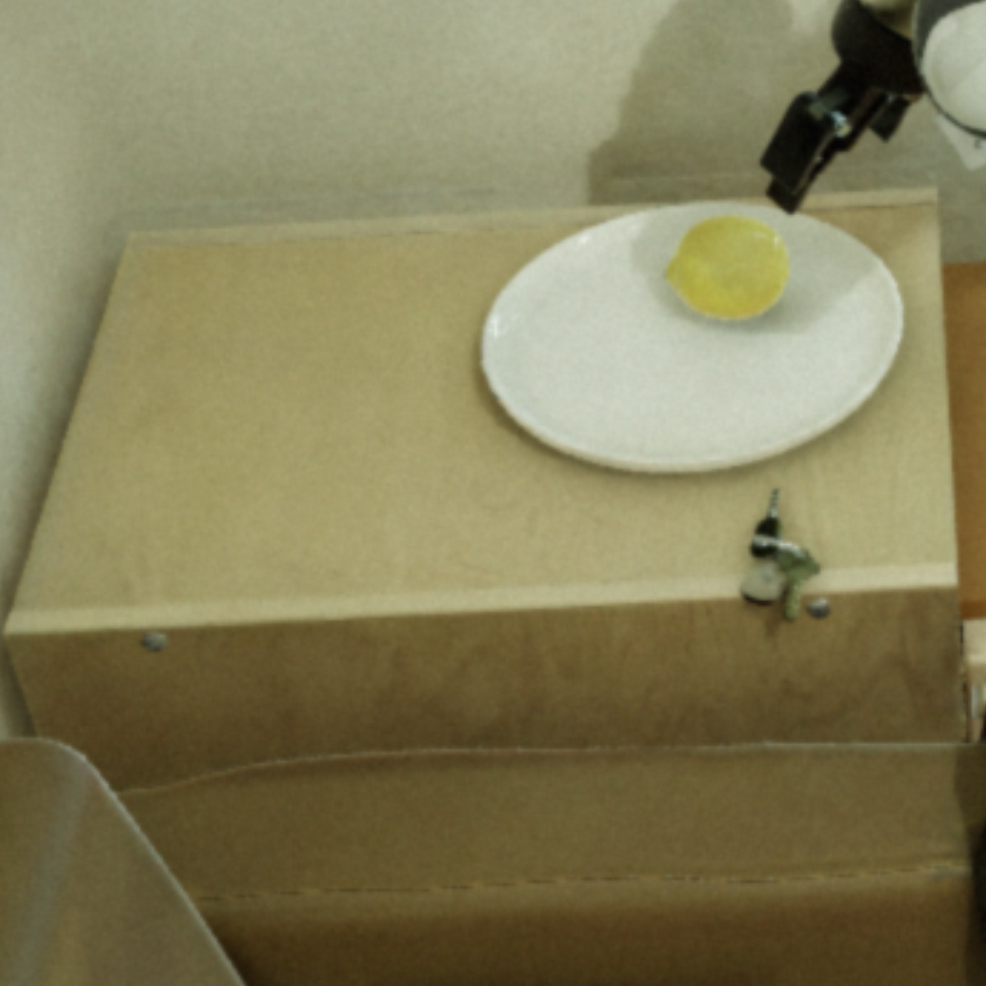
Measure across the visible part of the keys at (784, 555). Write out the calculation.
True size ≈ 4.3 cm
Endpoints: (751, 542), (819, 570)
Size in the image = √((819 - 751)² + (570 - 542)²) = 74 px
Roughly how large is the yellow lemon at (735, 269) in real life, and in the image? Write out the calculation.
True size ≈ 7.2 cm
Endpoints: (680, 242), (782, 293)
Size in the image = √((782 - 680)² + (293 - 242)²) = 114 px
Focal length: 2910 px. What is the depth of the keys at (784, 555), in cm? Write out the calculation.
Depth = focal length × true size / size in the image = 2910 × 4.3 / 74 = 169.1 cm
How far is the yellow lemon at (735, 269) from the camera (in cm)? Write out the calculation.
Depth = focal length × true size / size in the image = 2910 × 7.2 / 114 = 183.8 cm
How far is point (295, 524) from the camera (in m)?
1.734
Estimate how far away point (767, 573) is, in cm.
166.8
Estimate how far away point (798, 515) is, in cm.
171.5
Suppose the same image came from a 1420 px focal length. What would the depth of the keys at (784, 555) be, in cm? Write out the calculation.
Depth = focal length × true size / size in the image = 1420 × 4.3 / 74 = 82.5 cm
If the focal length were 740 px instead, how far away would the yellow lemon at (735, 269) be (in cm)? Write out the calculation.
Depth = focal length × true size / size in the image = 740 × 7.2 / 114 = 46.7 cm
